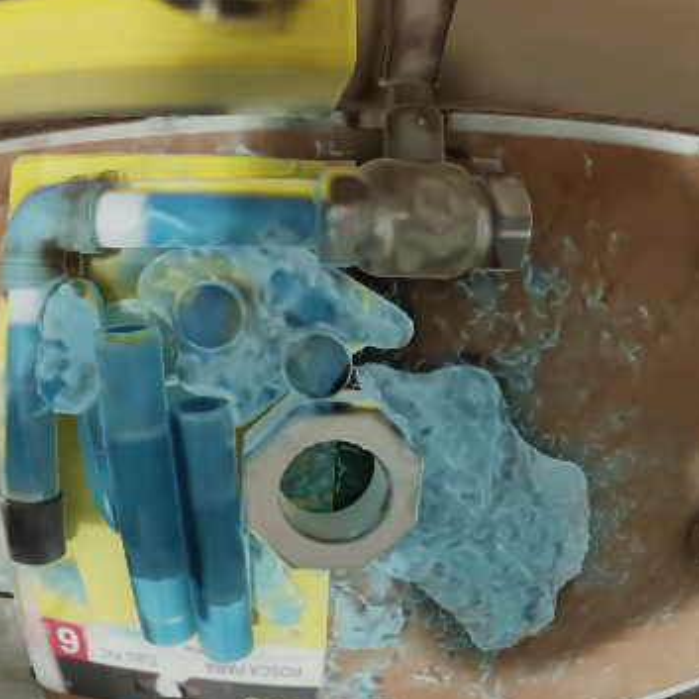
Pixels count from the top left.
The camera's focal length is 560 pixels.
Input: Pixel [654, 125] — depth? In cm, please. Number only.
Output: 32.7
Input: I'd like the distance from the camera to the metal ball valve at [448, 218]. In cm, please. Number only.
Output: 15.3
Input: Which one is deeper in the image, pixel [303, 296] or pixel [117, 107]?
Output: pixel [303, 296]
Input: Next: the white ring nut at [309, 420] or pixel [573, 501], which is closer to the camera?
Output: white ring nut at [309, 420]
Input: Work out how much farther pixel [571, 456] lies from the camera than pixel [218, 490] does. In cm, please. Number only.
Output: 4.3
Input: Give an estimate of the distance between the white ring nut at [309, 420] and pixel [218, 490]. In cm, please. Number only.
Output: 3.5
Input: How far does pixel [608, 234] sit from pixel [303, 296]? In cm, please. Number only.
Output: 12.2
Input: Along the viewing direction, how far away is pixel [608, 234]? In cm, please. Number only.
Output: 19.7
